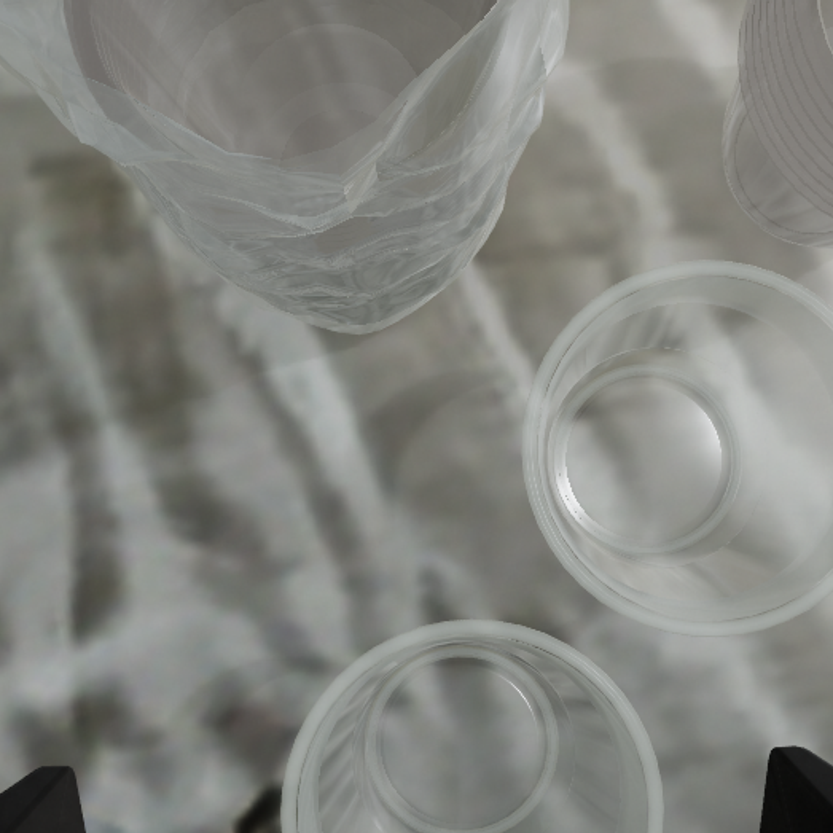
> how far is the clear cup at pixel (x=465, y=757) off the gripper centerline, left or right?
right: 0.6 cm
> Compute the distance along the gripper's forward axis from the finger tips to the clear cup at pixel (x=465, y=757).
6.8 cm
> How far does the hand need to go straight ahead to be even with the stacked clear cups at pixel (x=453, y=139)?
1.4 cm
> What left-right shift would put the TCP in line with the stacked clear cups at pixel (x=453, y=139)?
right: 0.3 cm
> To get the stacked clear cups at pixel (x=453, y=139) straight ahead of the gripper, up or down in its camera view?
up
